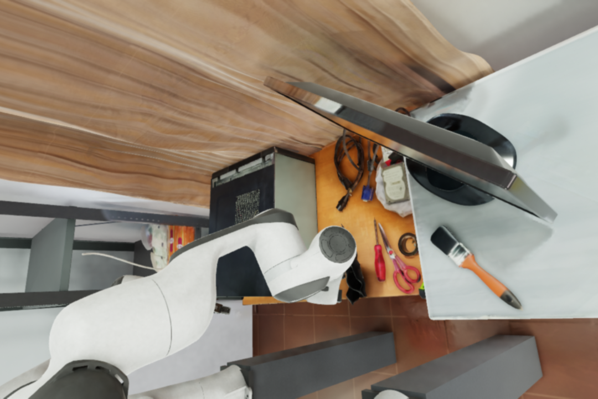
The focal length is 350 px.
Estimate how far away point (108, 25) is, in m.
0.566
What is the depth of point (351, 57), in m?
0.700
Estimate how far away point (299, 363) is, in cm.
128.3
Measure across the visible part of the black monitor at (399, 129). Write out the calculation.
True size ~ 41.1 cm
Edges: (305, 82), (546, 202)
Size in the image = sqrt((546 - 305)**2 + (202 - 82)**2) = 269 px
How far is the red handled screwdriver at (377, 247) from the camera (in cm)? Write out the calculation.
True size ~ 17.2 cm
Edges: (374, 219), (382, 281)
Size in the image = sqrt((382 - 374)**2 + (281 - 219)**2) = 63 px
Depth = focal length * true size / size in the image = 350 * 17.2 / 63 = 95.6 cm
